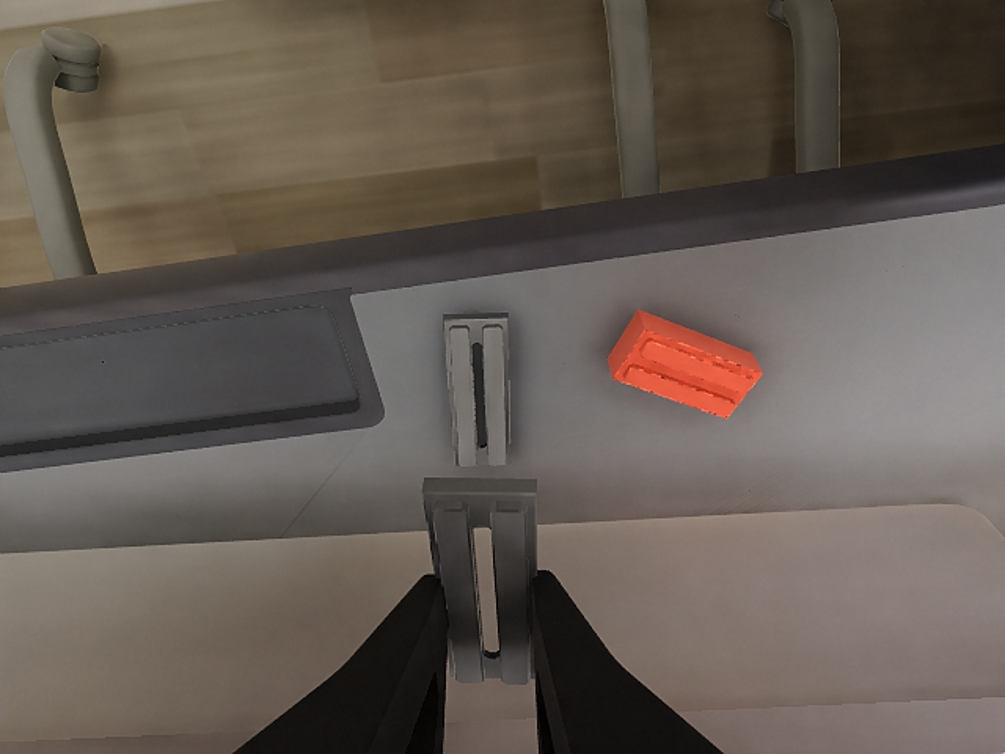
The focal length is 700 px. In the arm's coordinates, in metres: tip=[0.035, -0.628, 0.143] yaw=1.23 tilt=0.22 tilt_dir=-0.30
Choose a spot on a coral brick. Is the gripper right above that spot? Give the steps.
Coral brick: pixel (647, 338)
Going straight down, the gripper lands at: (488, 355)
Offset right in the picture ~ 0.037 m
Offset up in the picture ~ 0.006 m
Picture right, in the arm's axes = (cos(yaw), sin(yaw)) = (cos(1.23), sin(1.23)) = (0.334, 0.942)
Picture up, in the arm's axes = (-sin(yaw), cos(yaw)) = (-0.942, 0.334)
Move = offset right * picture right + offset up * picture up = 0.037 * (0.334, 0.942) + 0.006 * (-0.942, 0.334) = (0.007, 0.037) m
New position = tip + move = (0.035, -0.628) + (0.007, 0.037) = (0.042, -0.591) m
Distance to move = sqrt(0.007**2 + 0.037**2) = 0.038 m
Lined up (within 0.02 m)? 0.038 >= 0.02, so no
